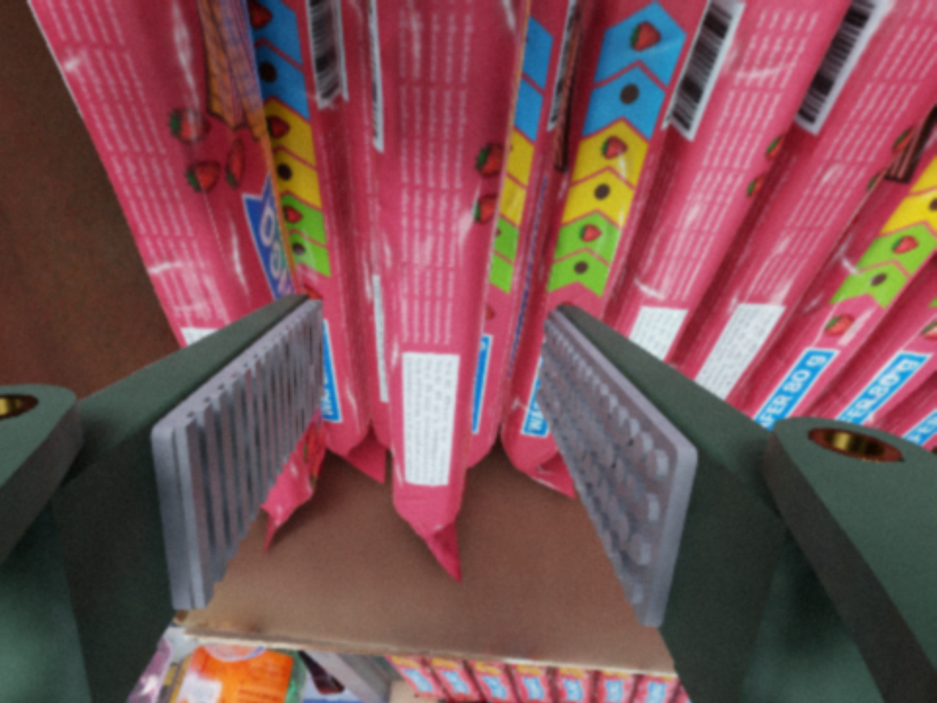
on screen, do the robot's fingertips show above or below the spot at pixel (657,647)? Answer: above
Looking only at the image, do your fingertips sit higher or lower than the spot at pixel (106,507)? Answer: higher
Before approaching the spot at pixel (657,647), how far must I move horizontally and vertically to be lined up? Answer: 86 millimetres right / 134 millimetres down
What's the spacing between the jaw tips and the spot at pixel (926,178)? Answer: 136 millimetres
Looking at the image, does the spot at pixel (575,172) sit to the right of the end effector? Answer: yep
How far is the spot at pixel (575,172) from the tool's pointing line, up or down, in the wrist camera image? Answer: 38 millimetres up
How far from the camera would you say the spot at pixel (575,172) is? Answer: 147 millimetres
